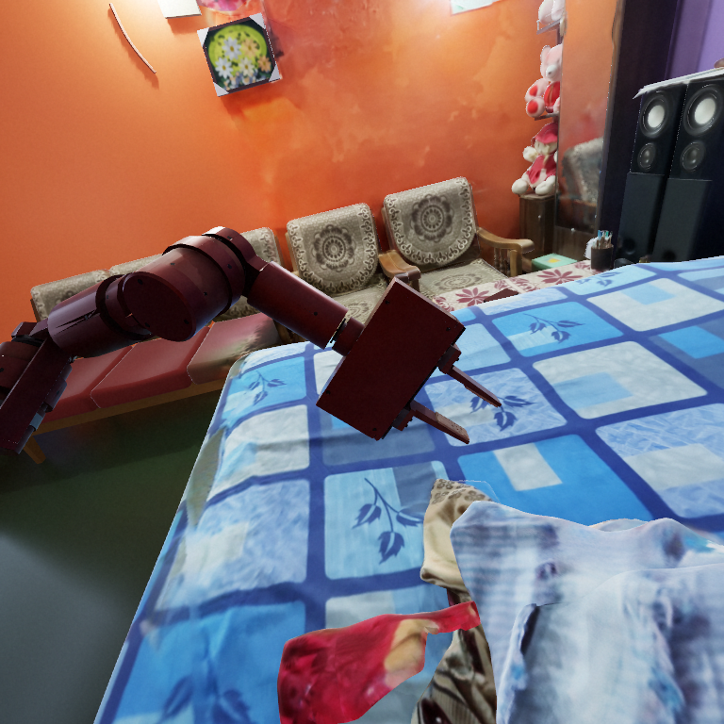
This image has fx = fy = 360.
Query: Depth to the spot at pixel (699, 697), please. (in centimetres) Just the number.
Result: 21.6
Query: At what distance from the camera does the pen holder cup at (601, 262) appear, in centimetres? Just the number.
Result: 153.0
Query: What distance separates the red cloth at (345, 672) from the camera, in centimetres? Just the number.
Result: 35.2
